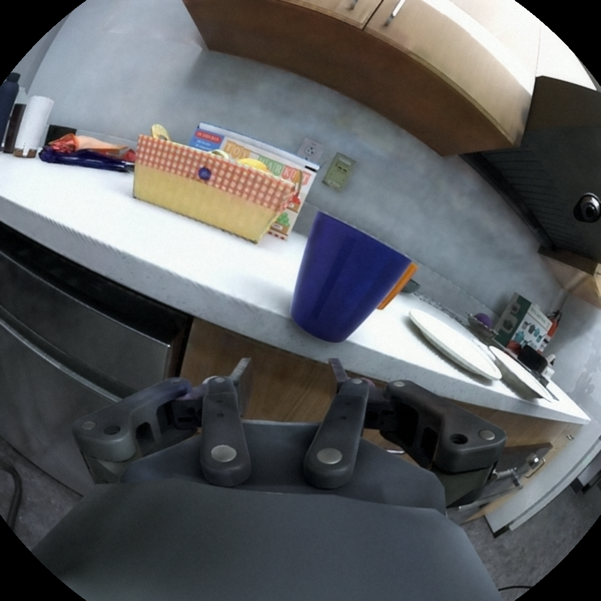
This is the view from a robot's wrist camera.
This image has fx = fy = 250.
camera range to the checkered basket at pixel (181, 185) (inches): 12.4
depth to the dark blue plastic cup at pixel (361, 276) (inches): 6.0
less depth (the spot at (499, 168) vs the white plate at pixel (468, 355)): white plate at pixel (468, 355)
